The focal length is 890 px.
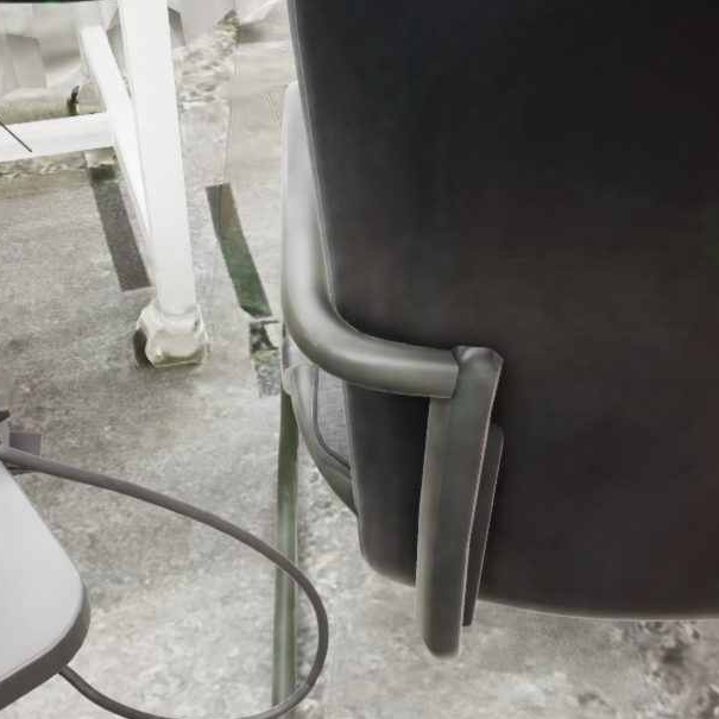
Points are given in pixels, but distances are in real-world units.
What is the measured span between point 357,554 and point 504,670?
0.765 feet

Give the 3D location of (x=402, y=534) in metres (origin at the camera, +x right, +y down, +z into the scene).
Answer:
(0.030, 0.122, 0.623)

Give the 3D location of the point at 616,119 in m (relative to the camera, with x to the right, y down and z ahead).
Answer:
(0.081, -0.075, 0.279)

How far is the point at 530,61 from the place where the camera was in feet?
0.852

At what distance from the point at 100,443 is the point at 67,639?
3.523 feet

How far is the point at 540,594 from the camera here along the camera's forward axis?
651mm

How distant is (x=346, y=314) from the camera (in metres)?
0.462

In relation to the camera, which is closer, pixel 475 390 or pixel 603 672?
pixel 475 390

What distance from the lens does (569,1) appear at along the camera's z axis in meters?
0.240

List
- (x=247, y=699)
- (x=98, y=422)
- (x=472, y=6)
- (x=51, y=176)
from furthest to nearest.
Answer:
(x=51, y=176)
(x=98, y=422)
(x=247, y=699)
(x=472, y=6)

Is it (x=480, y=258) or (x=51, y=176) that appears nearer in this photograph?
(x=480, y=258)

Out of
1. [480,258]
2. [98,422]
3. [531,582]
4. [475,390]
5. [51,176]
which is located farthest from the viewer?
[51,176]

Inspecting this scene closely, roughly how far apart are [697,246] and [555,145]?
8.3cm

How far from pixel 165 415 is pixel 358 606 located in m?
0.423

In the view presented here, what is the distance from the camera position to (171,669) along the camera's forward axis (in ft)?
3.363

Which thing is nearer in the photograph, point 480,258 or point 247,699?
point 480,258

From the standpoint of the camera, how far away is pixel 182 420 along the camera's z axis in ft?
4.298

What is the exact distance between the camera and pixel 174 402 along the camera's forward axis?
1.336 metres

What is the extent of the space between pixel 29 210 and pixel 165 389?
571 mm

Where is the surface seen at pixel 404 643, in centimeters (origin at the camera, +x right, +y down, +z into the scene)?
(5.4, 33.7, 105.9)

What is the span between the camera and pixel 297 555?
1.144m

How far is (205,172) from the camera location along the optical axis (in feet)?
5.938

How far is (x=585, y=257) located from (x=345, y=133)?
108 millimetres
